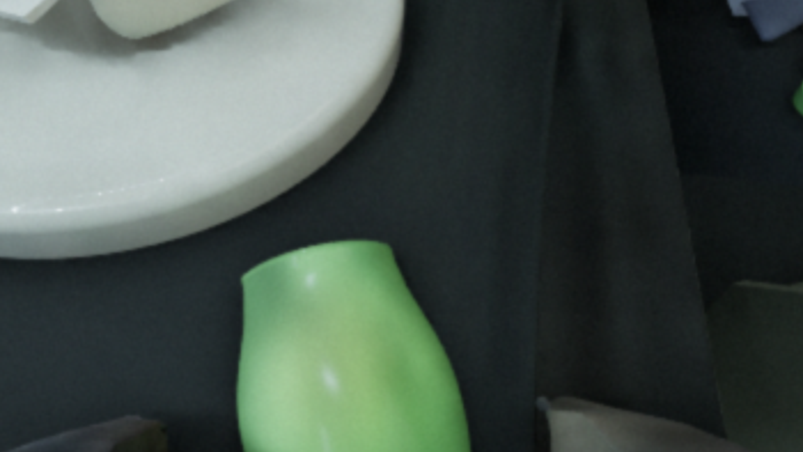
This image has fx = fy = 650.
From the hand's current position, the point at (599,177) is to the right.
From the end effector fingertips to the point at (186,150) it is 5 centimetres.
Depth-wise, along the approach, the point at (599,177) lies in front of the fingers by 4 centimetres.
